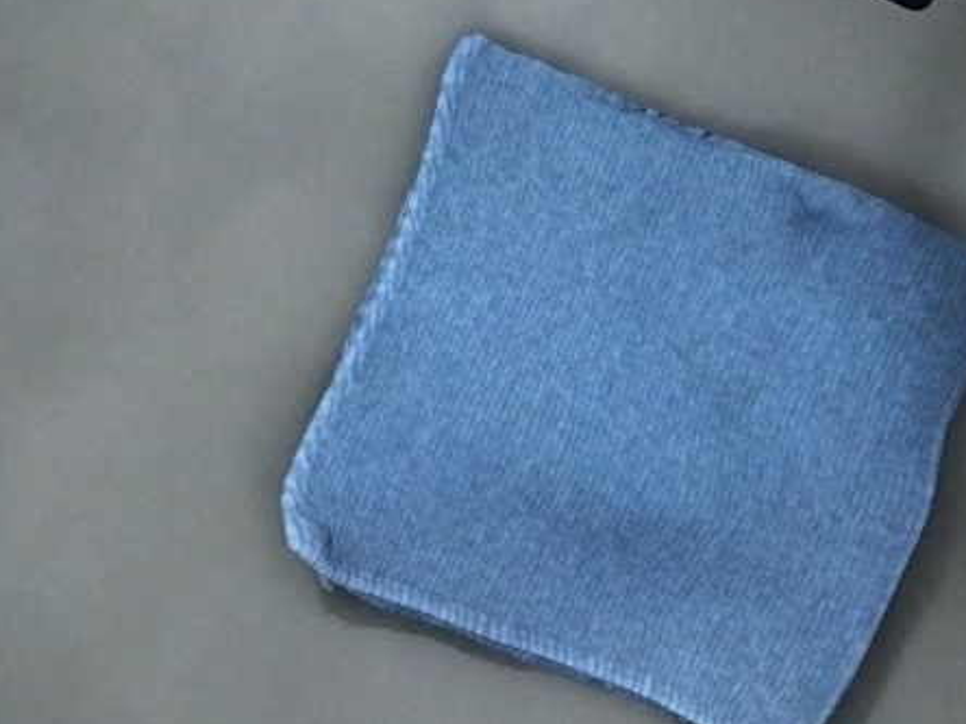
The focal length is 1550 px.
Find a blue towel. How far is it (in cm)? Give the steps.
Position in the image: (586, 305)
Opposite edges: (363, 296), (924, 522)
Span in the image = sqrt((924 - 363)**2 + (522 - 296)**2) = 605 px
True span ~ 15.1 cm
Depth = focal length * true span / span in the image = 1550 * 15.1 / 605 = 38.7 cm
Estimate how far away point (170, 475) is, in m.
0.423
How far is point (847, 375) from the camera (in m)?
0.391
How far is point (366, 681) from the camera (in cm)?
41.6
